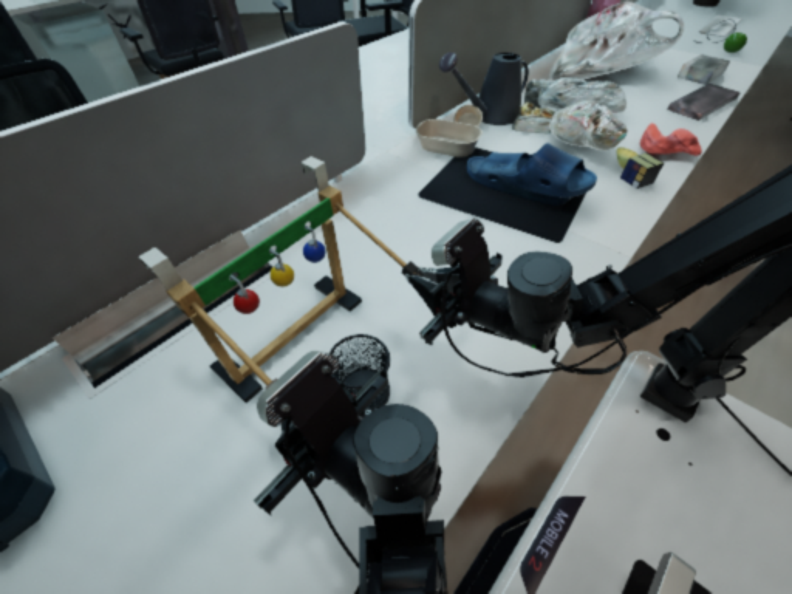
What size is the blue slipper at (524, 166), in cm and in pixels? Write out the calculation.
Actual span ≈ 26.7 cm
Opposite edges: (487, 156), (593, 187)
Apparent span = sqrt((593 - 487)^2 + (187 - 156)^2) = 110 px
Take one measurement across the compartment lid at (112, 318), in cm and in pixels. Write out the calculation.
Actual span ≈ 7.0 cm
Opposite edges: (105, 306), (125, 339)
Apparent span = sqrt((125 - 105)^2 + (339 - 306)^2) = 39 px
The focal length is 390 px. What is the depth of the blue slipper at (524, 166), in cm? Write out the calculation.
Depth = focal length * actual span / apparent span = 390 * 26.7 / 110 = 94.7 cm
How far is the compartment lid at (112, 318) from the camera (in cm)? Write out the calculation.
Depth = focal length * actual span / apparent span = 390 * 7.0 / 39 = 70.0 cm
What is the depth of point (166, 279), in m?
0.439
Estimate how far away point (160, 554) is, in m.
0.489
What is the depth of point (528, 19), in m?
1.338
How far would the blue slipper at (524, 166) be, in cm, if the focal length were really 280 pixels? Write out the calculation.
Depth = focal length * actual span / apparent span = 280 * 26.7 / 110 = 68.0 cm
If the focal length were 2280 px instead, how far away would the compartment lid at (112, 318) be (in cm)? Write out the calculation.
Depth = focal length * actual span / apparent span = 2280 * 7.0 / 39 = 409.2 cm
